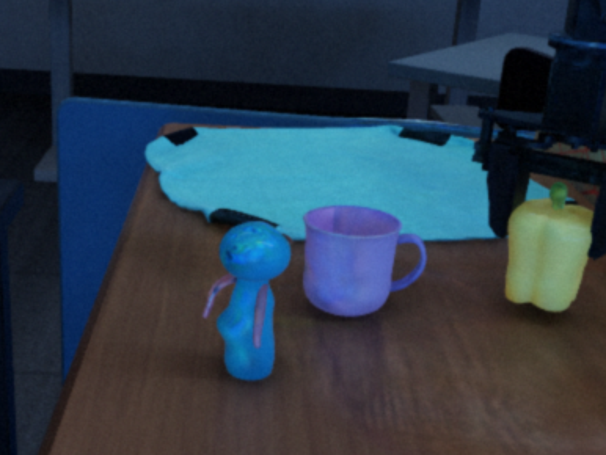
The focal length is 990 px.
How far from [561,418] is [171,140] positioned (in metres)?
0.47

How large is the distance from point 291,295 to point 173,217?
0.470 ft

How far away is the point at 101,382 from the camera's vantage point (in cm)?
43.5

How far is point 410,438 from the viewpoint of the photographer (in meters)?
0.41

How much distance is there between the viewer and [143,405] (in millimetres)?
418

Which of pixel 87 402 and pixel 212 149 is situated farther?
pixel 212 149

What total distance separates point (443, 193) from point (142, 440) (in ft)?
1.33

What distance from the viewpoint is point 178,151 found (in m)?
0.80

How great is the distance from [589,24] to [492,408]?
0.630ft

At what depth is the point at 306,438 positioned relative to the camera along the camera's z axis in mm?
403

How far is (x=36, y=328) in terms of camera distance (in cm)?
205.1

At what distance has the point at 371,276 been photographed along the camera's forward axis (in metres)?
0.51

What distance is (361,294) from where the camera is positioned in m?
0.51

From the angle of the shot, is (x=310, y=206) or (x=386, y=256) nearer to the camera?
(x=386, y=256)

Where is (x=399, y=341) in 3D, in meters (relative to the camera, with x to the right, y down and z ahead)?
(0.049, 0.058, 0.498)

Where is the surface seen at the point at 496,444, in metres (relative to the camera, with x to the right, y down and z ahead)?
(0.081, 0.091, 0.409)
